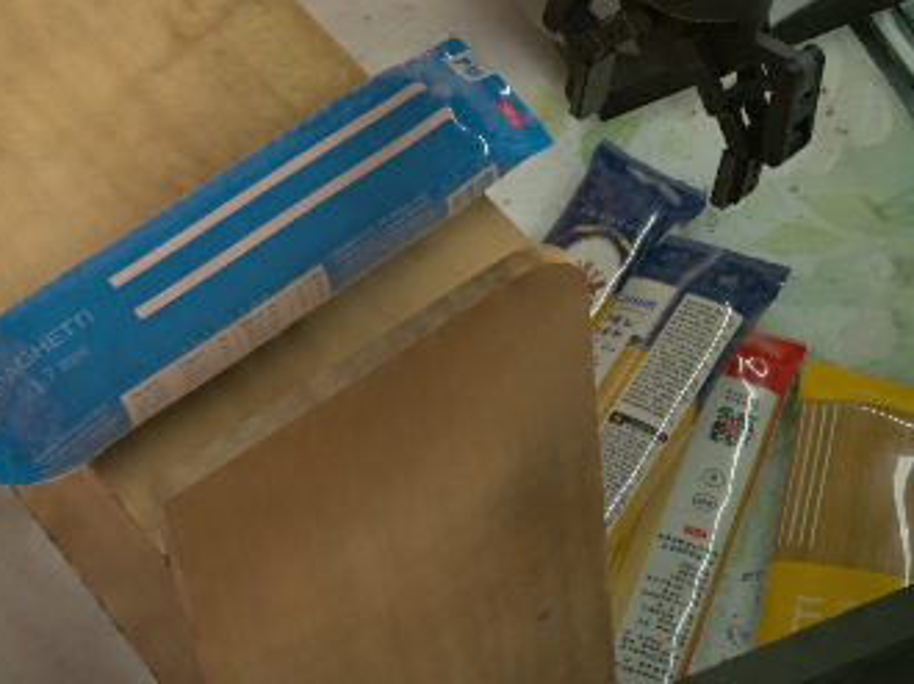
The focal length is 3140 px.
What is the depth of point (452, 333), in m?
1.228
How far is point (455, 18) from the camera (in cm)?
191.8
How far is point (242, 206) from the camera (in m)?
1.293
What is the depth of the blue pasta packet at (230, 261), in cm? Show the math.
Actual size ≈ 7.1 cm
Edge pixels: (188, 193), (276, 334)
Size in pixels = √((276 − 188)² + (334 − 193)²) = 166 px
Distance from the camera = focal length × actual size / size in pixels = 3140 × 7.1 / 166 = 134.3 cm
